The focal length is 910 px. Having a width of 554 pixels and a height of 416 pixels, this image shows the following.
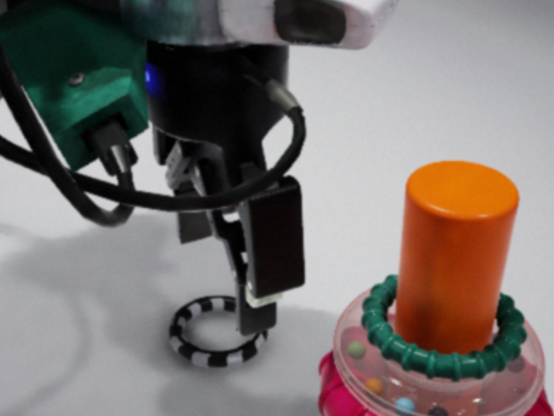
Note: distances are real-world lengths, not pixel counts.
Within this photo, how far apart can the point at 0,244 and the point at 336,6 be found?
1.148ft

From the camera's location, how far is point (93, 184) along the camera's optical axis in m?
0.293

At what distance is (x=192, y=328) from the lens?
1.861ft

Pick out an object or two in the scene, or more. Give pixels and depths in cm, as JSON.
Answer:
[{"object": "dark green ring", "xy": [422, 362], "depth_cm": 35.6}]

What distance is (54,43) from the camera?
0.411 meters

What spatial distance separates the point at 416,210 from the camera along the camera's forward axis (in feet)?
1.122

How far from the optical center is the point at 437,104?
82.5 centimetres

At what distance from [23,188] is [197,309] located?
210 millimetres

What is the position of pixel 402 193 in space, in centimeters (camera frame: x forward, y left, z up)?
(70.2, -9.3, 1.2)

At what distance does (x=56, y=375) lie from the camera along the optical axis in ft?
1.734

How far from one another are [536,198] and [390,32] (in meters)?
0.324

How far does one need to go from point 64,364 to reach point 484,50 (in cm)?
56.5

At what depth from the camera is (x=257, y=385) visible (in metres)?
0.528

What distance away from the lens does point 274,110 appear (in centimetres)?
45.1

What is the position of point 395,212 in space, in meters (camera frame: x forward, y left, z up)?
(0.679, -0.085, -0.003)
